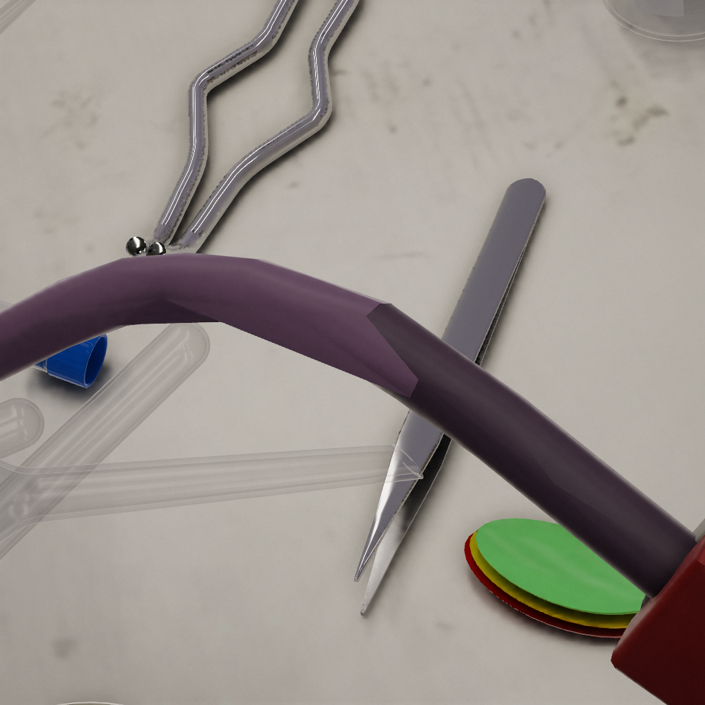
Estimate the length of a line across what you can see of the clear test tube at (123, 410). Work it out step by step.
Physical size ≈ 1.2 cm
Edges: (101, 387), (138, 426)
Size in the image = √((138 − 101)² + (426 − 387)²) = 54 px
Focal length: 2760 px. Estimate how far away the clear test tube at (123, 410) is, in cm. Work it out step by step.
Depth = focal length × physical size / size in the image = 2760 × 1.2 / 54 = 61.3 cm
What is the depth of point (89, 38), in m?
0.690
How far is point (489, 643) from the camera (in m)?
0.554
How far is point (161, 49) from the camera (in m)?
0.684
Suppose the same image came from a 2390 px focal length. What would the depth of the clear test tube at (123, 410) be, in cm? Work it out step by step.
Depth = focal length × physical size / size in the image = 2390 × 1.2 / 54 = 53.1 cm
